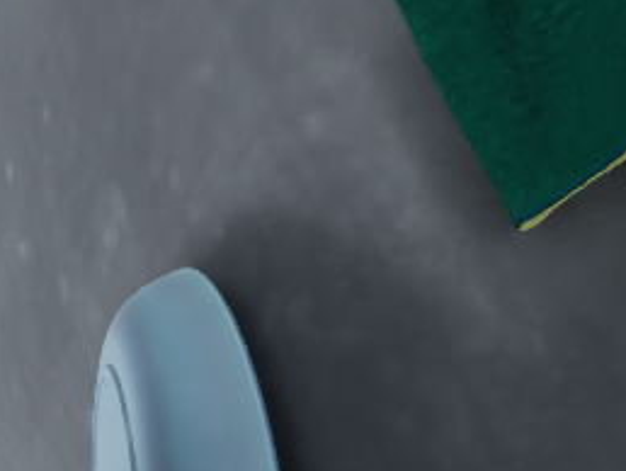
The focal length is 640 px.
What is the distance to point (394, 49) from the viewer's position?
0.196 meters

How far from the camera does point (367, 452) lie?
0.200 m

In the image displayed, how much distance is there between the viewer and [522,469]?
161 millimetres

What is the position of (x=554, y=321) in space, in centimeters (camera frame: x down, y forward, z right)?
(2.2, 15.9, 6.3)

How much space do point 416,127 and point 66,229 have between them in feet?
0.819

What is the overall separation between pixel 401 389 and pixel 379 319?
0.023 meters

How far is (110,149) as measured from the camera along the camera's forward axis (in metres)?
0.326

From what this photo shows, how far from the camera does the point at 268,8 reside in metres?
0.237

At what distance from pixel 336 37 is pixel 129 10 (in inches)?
6.05

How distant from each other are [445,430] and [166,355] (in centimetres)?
8.4

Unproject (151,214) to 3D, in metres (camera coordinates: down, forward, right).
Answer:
(-0.010, 0.294, -0.076)

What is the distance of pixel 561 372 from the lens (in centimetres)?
15.6

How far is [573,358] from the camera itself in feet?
0.506

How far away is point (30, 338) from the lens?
40.3cm

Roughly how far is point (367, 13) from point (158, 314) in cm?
11.7

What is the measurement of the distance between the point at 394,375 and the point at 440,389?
0.017m

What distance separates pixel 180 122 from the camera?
279mm

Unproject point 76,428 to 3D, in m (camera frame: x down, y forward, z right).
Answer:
(0.116, 0.349, -0.135)
